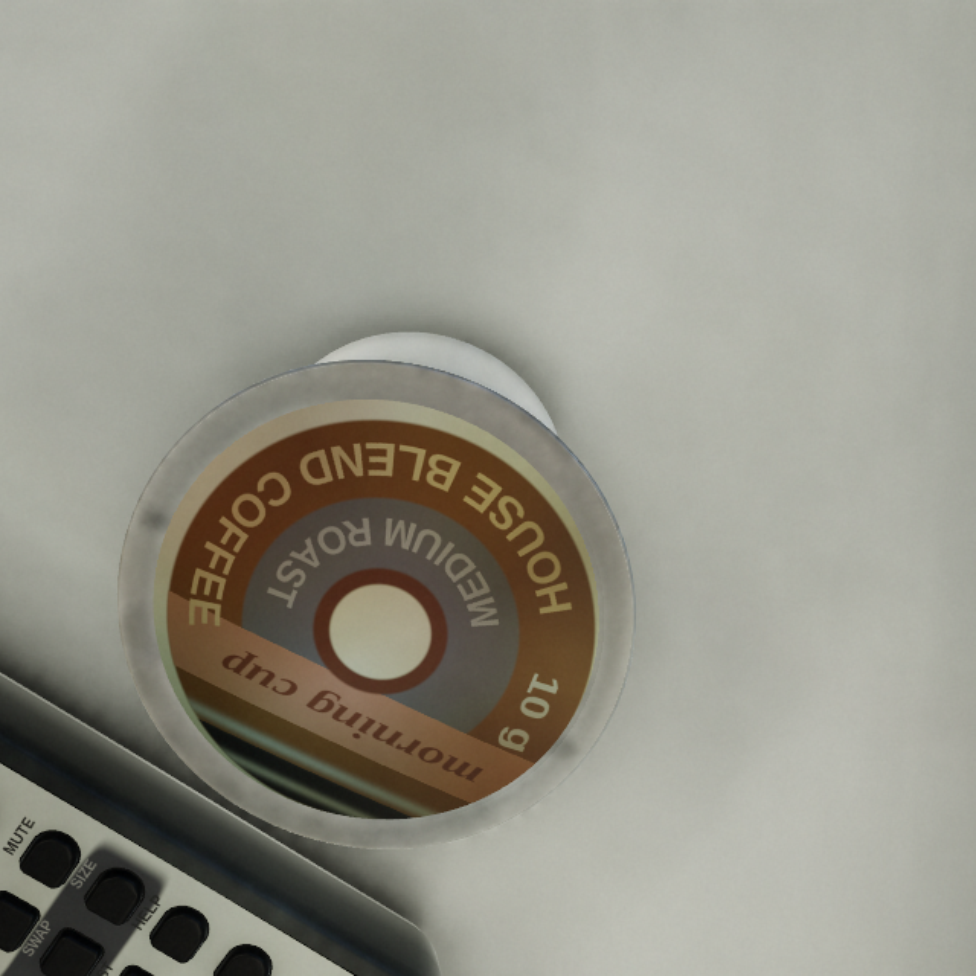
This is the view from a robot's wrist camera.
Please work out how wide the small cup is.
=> Approximately 48 mm.
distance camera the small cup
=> Close to 157 mm.
